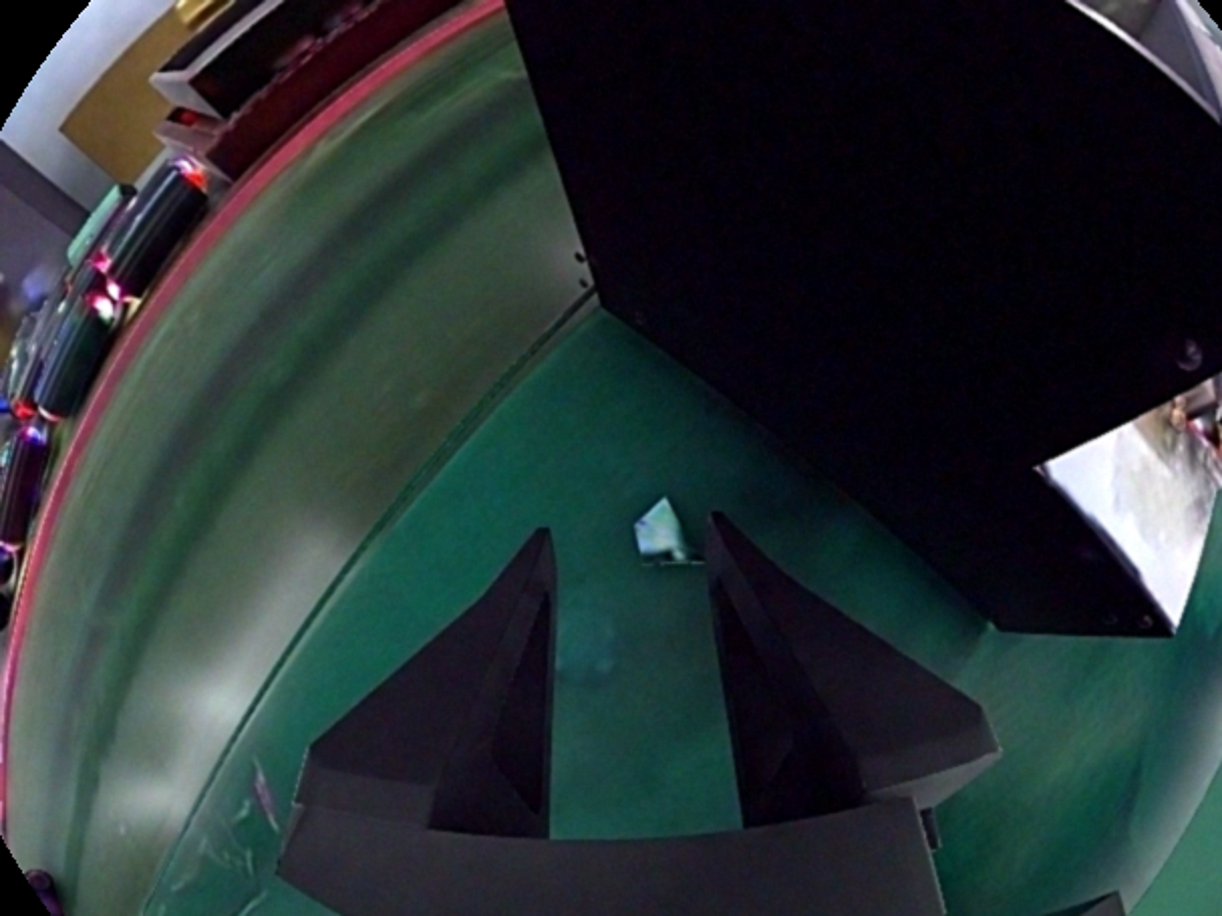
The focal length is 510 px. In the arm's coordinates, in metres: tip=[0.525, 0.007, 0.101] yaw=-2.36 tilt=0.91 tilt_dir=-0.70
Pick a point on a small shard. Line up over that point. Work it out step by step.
Small shard: at (669, 538)
Spot straight below the gripper: (645, 555)
Offset right in the image ≈ 0.008 m
Offset up in the image ≈ 0.005 m
Image right, in the arm's axes = (cos(yaw), sin(yaw)) = (cos(-2.36), sin(-2.36)) = (-0.710, -0.704)
Image up, in the arm's axes = (-sin(yaw), cos(yaw)) = (0.704, -0.710)
Move = offset right * image right + offset up * image up = 0.008 * (-0.710, -0.704) + 0.005 * (0.704, -0.710) = (-0.002, -0.009) m
New position = tip + move = (0.525, 0.007) + (-0.002, -0.009) = (0.523, -0.002) m
Length of the move = sqrt((-0.002)^2 + (-0.009)^2) = 0.009 m
Lined up already (within 0.02 m)? 0.009 < 0.02, so yes
